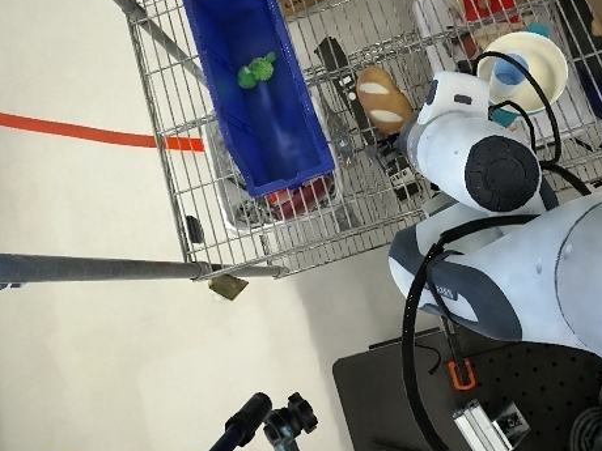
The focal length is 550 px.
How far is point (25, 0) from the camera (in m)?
1.963
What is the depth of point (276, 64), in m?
0.948
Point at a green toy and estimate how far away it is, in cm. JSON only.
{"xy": [261, 73], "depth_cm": 91.7}
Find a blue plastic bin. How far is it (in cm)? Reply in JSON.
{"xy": [280, 110], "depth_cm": 93.1}
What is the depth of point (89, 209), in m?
1.760
